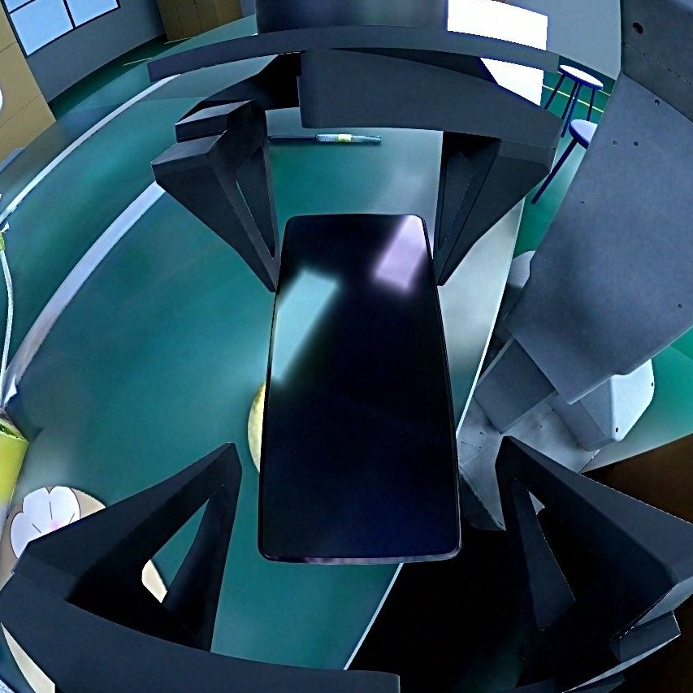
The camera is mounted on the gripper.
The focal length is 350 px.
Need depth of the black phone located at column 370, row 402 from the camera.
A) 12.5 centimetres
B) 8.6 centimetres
A
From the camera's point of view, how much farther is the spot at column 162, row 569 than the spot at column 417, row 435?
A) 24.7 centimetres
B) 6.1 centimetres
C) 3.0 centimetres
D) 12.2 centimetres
B
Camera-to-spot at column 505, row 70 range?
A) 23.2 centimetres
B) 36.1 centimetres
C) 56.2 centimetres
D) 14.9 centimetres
C
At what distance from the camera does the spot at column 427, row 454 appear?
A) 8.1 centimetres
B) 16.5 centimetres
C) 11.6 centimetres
C
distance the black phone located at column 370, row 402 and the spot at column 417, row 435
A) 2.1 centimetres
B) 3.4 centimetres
A
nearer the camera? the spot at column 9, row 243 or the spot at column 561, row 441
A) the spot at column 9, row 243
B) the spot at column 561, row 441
A
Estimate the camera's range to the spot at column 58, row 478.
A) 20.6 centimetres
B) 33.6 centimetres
A
